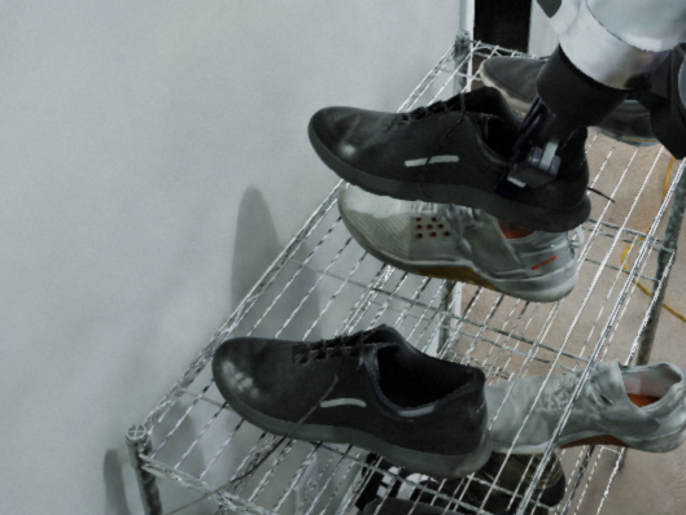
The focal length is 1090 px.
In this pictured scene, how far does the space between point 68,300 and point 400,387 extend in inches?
14.11

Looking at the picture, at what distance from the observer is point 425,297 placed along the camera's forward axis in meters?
2.210

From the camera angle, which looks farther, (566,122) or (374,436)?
(374,436)

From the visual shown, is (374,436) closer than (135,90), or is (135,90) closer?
(135,90)

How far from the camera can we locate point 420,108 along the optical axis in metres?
1.139

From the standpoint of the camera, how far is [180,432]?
1332 mm

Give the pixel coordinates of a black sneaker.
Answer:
(397,400)

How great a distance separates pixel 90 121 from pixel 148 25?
116mm

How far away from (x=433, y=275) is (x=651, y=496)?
1.042m

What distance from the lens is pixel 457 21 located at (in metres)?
1.912

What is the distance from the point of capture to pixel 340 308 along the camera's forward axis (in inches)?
68.84

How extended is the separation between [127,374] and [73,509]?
14.9 centimetres

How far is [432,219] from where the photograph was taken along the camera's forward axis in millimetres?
1291

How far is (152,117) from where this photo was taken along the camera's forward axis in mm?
1075

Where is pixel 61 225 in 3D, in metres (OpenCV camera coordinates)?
(-0.257, -0.030, 0.983)

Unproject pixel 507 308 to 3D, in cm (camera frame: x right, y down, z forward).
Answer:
(37.7, 11.5, 251.8)

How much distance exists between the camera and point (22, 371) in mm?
991
